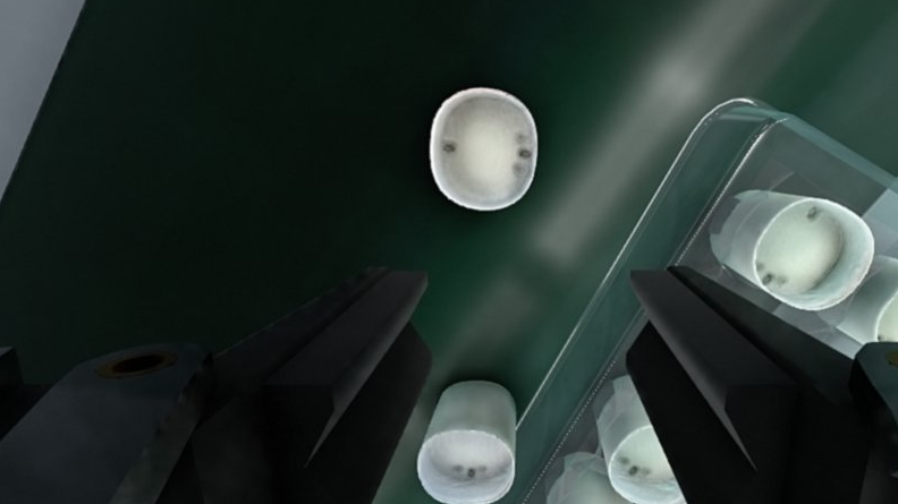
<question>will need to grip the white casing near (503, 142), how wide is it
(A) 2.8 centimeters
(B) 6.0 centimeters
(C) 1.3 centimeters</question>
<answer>A</answer>
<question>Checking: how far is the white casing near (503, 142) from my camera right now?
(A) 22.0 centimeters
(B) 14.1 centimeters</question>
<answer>B</answer>
